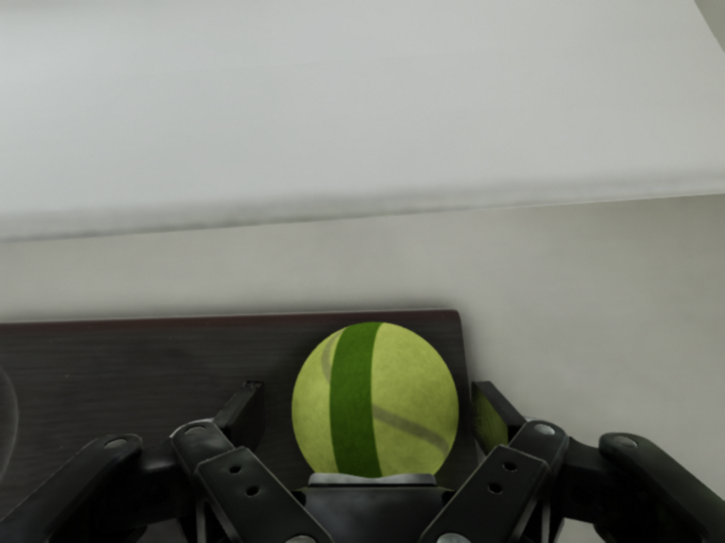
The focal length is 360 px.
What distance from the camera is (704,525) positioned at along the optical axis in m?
0.067

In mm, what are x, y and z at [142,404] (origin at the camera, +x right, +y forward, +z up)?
(-106, 173, -65)

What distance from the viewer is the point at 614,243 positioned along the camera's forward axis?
0.662 ft

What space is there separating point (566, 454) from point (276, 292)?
0.479ft

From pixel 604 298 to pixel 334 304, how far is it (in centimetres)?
14.4

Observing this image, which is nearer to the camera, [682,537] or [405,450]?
[682,537]

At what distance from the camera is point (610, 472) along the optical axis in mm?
92

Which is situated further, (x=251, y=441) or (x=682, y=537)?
(x=251, y=441)

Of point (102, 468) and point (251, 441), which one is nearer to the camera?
point (102, 468)

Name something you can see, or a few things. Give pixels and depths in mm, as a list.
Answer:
- yellow tennis ball (361, 401): 113 mm

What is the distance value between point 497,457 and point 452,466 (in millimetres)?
82

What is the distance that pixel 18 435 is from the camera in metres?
0.158

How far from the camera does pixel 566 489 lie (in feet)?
0.314

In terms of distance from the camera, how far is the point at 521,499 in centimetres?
6.9

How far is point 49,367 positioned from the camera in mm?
168

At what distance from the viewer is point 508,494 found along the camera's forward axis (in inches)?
2.75

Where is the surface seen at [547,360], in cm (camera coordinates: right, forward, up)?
(9.4, 18.1, -4.5)

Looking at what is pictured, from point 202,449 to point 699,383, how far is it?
0.736ft
